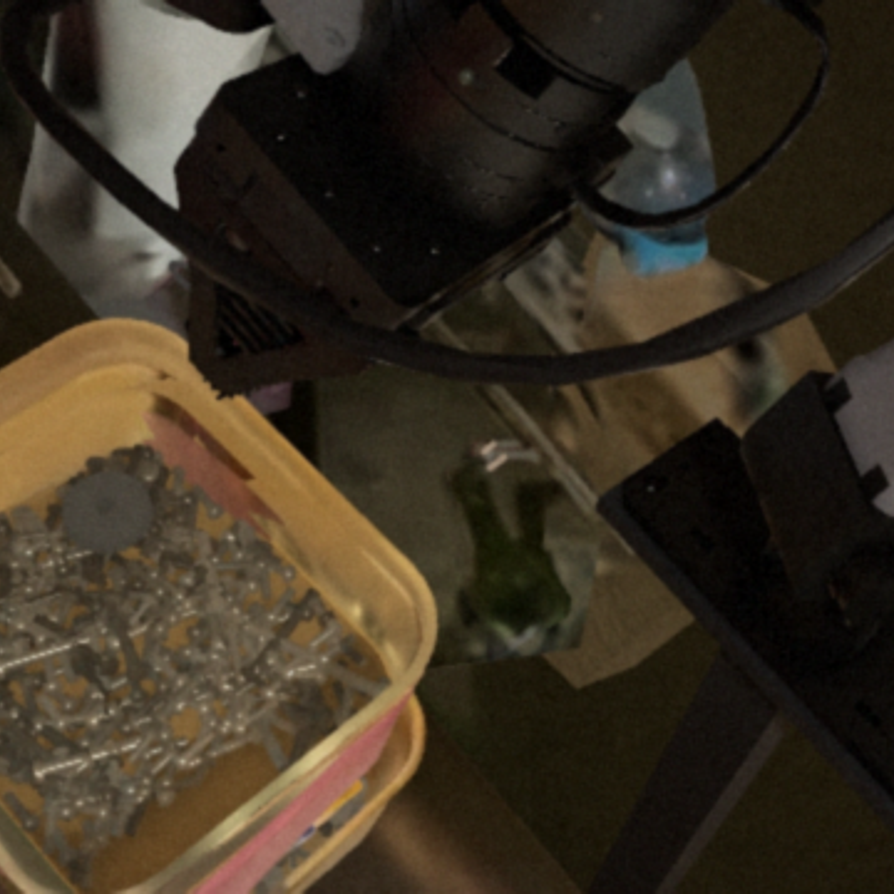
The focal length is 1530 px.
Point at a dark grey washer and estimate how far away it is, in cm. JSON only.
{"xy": [110, 537], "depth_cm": 54.8}
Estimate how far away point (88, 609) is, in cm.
54.5
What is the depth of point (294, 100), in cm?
35.0
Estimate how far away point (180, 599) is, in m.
0.549
